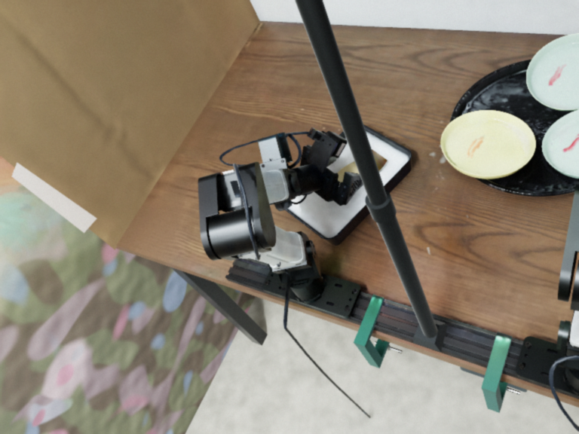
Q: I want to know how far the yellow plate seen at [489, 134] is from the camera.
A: Approximately 119.8cm.
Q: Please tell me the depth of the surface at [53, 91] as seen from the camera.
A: The surface at [53, 91] sits about 118.6cm away.
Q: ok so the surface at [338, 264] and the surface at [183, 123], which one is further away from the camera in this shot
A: The surface at [183, 123] is the farther one.
